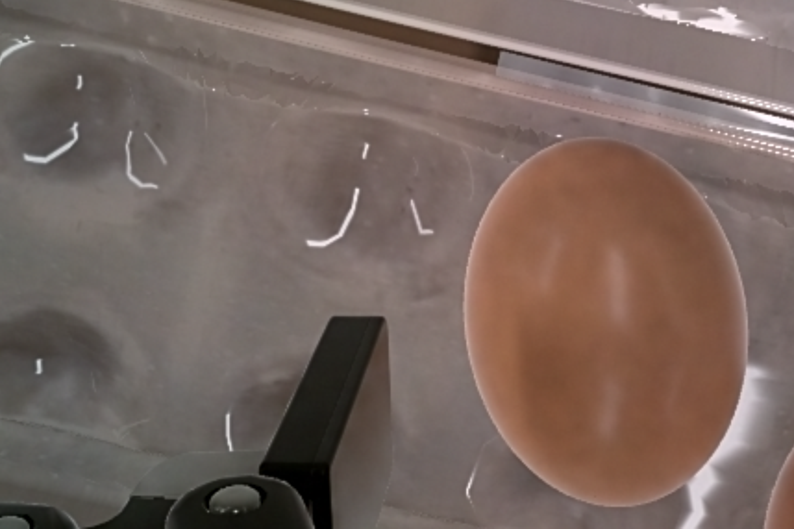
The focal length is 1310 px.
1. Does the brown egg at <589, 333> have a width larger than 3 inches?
no
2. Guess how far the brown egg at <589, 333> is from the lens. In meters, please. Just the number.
0.179
